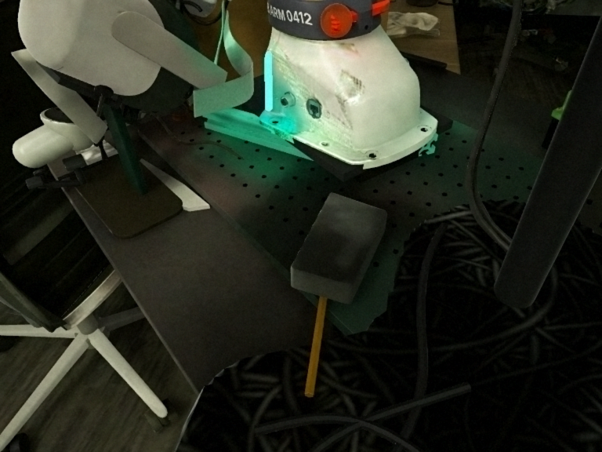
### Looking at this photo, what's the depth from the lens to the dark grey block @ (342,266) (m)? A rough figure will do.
0.36 meters

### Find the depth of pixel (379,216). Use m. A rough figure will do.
0.41 meters

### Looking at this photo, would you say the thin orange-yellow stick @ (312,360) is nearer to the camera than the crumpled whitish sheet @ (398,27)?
Yep

